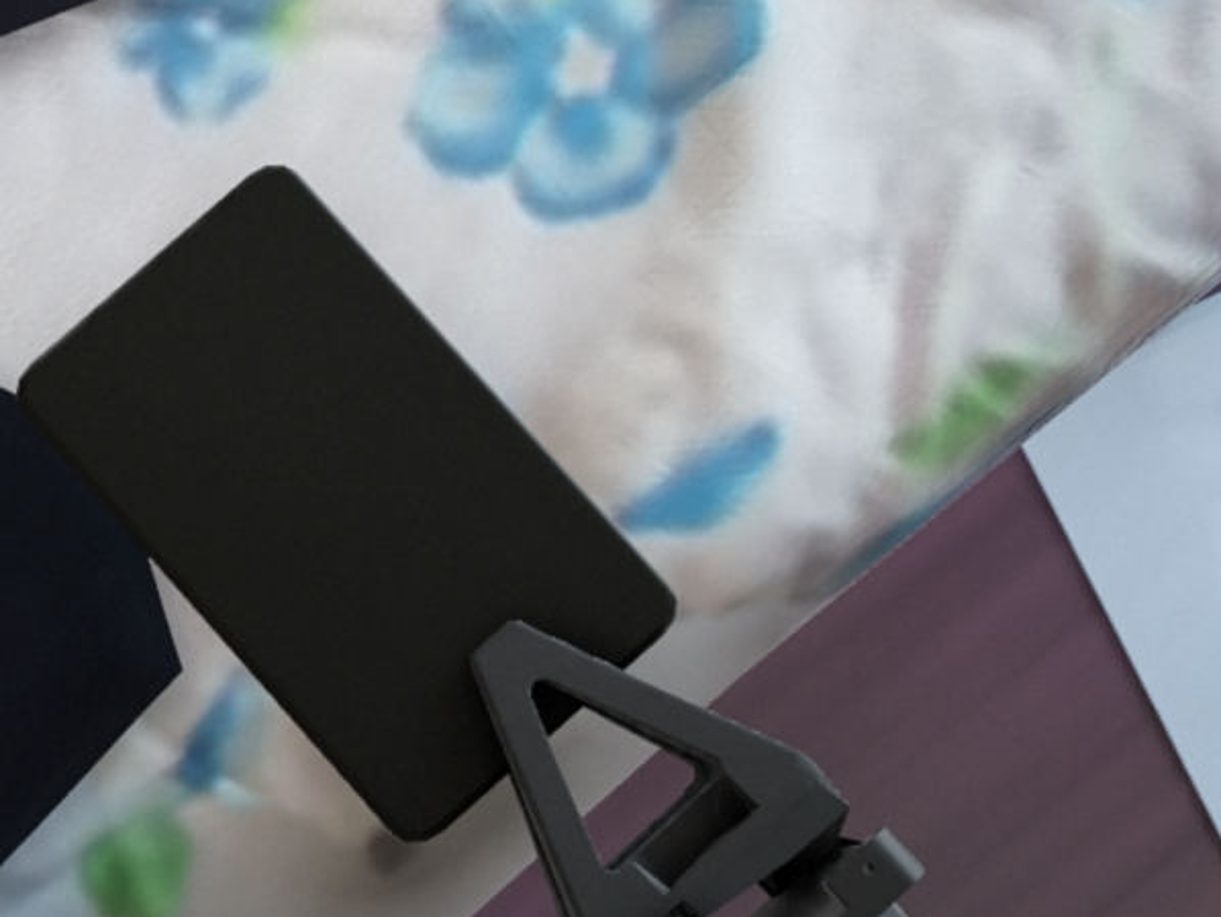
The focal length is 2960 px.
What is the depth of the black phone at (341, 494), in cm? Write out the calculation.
Real span ~ 12.2 cm
Edge pixels: (142, 267), (477, 649)
Span in pixels = sqrt((477 - 142)**2 + (649 - 267)**2) = 508 px
Distance from the camera = focal length * real span / span in pixels = 2960 * 12.2 / 508 = 71.1 cm
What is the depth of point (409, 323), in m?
0.713
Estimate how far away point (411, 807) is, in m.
0.698
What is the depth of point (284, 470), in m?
0.709
